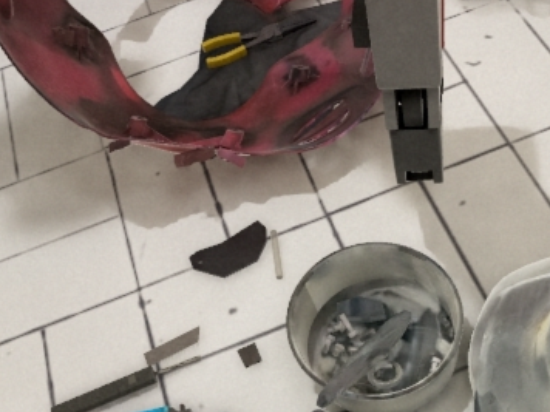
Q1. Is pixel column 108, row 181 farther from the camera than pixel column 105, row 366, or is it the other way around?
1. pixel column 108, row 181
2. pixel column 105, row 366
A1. 1

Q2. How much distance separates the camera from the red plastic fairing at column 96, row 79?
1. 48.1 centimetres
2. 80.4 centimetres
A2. 2

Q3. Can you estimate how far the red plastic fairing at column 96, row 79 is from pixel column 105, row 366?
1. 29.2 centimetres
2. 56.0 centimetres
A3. 1

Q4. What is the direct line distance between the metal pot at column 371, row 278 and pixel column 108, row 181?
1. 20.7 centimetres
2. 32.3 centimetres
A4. 2

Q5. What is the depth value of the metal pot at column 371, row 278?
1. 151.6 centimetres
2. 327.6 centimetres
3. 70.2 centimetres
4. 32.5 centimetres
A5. 3

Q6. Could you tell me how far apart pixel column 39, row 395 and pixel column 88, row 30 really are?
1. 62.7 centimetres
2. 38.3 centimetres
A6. 2

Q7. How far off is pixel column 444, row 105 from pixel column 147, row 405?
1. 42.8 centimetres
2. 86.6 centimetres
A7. 1

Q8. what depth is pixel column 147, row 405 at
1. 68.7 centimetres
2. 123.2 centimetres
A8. 1

